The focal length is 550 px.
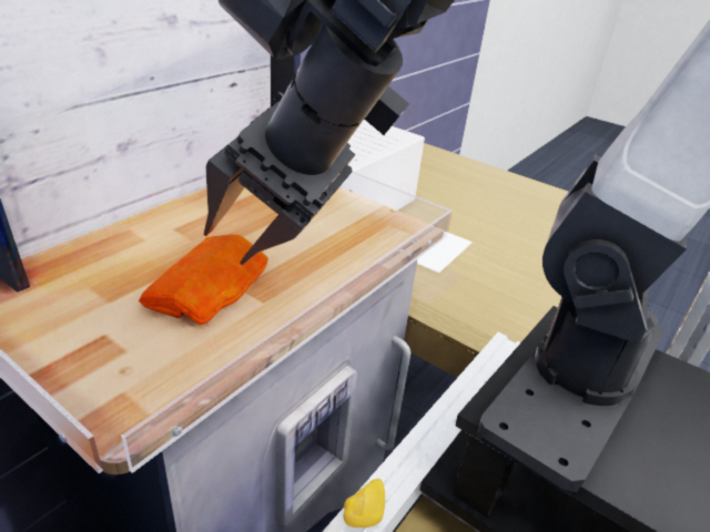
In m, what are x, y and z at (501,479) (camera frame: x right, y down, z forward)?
(0.105, 0.153, 0.396)

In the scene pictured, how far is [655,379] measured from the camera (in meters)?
0.42

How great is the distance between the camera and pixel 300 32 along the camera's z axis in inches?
14.02

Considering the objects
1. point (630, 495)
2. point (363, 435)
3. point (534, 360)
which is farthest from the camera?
point (363, 435)

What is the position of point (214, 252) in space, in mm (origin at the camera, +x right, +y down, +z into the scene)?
(-126, -12, 497)

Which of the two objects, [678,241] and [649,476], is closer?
[678,241]

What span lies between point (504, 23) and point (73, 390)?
5.571 feet

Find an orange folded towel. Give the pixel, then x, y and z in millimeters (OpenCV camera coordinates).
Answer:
(220, 268), at (-118, 2, 483)

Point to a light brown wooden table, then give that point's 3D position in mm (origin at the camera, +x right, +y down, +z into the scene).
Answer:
[437,321], at (106, 72, 709)

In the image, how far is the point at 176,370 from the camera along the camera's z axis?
0.41 metres

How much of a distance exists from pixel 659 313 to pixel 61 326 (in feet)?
5.05

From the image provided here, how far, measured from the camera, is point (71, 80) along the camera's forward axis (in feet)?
1.59

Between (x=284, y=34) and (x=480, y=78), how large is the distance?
4.947ft

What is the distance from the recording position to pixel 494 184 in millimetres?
1089

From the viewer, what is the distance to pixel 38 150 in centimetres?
48.7

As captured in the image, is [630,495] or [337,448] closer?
[630,495]

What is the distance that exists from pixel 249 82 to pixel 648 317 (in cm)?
49.7

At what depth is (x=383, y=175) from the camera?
87.3 cm

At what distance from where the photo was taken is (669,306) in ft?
5.15
